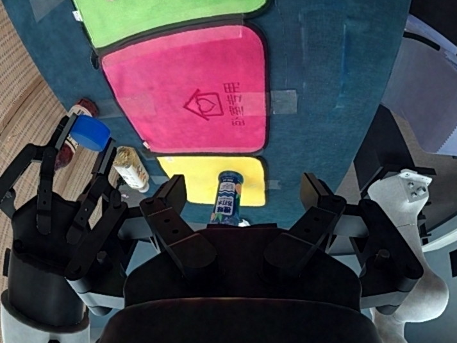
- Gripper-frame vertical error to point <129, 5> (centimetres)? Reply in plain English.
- Estimate: 21.0 centimeters up.
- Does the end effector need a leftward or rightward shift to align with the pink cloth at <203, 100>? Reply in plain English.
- Pretty sure it's left.
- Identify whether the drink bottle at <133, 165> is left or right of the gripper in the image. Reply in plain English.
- Left.
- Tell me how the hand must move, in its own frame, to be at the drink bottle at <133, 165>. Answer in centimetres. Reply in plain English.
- Using the gripper's own axes, the move from the fingertips to the drink bottle at <133, 165> is 29.1 centimeters left, 10.3 centimeters down and 32.0 centimeters forward.
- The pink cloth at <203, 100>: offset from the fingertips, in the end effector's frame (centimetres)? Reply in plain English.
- You'd move 7.2 centimeters left, 5.0 centimeters up and 23.0 centimeters forward.
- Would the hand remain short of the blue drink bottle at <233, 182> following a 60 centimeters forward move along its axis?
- no
